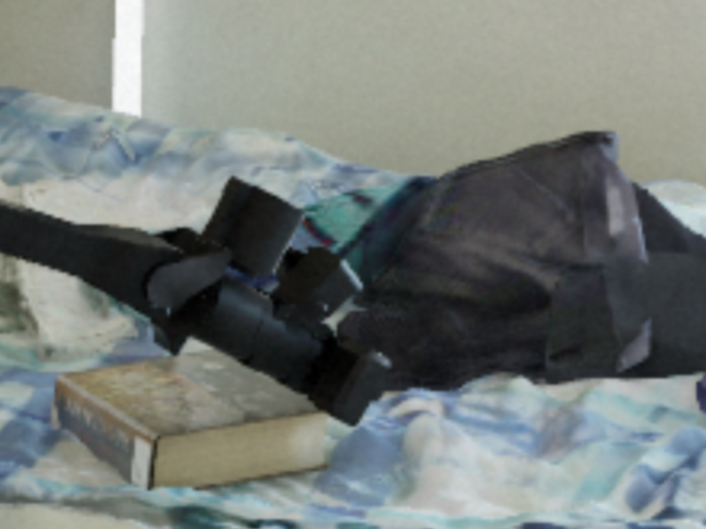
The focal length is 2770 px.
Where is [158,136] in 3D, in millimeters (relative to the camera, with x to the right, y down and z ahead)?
(-222, -147, 3200)

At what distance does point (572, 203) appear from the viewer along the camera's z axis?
2718 mm

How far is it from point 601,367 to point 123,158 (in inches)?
29.79

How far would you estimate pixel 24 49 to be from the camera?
3.636 metres

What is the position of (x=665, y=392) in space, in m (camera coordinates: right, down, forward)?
(0.288, 0.118, 2.539)

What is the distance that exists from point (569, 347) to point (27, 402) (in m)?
0.504

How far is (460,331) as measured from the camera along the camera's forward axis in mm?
2597

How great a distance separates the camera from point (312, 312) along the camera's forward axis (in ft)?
7.280

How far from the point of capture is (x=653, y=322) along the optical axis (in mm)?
2596

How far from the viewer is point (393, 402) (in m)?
2.481

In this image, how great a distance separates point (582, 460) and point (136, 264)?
441 mm

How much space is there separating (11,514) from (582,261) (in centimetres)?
66.2

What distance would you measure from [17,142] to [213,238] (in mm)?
986

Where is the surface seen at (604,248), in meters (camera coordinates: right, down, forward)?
(0.242, -0.016, 2.655)

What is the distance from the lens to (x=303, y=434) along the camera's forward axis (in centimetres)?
227.0

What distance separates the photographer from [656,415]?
2484mm

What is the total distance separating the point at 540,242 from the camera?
8.858 feet
